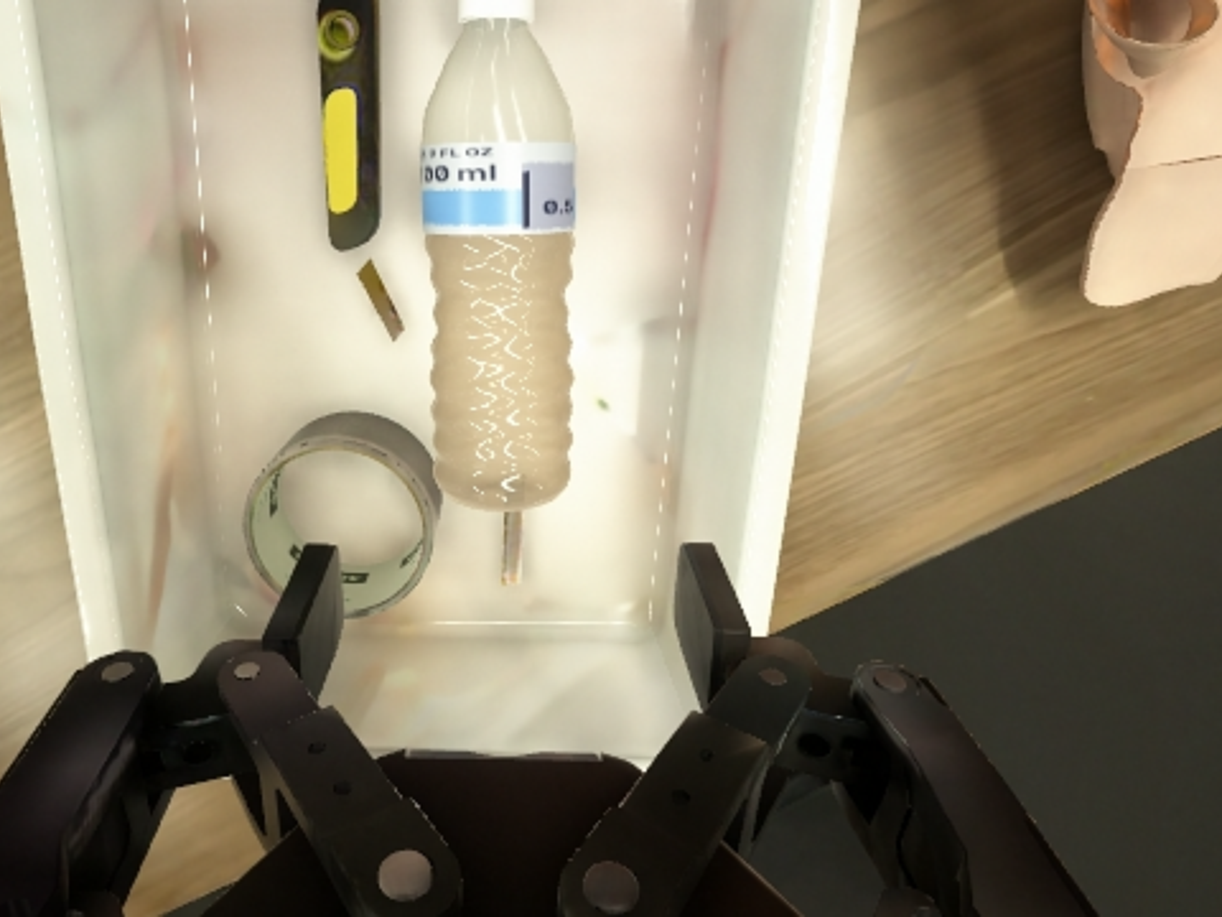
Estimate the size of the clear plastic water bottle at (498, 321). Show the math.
Real size ≈ 18.5 cm
Opposite edges: (498, 18), (498, 511)
Apparent size = 511 - 18 = 493 px
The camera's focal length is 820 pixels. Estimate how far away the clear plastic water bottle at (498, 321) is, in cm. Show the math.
Depth = focal length · real size / apparent size = 820 · 18.5 / 493 = 30.8 cm
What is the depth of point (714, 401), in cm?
34.0
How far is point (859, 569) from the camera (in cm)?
41.4
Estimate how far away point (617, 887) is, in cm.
9.1
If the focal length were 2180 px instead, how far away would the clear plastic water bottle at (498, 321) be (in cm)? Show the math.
Depth = focal length · real size / apparent size = 2180 · 18.5 / 493 = 81.8 cm
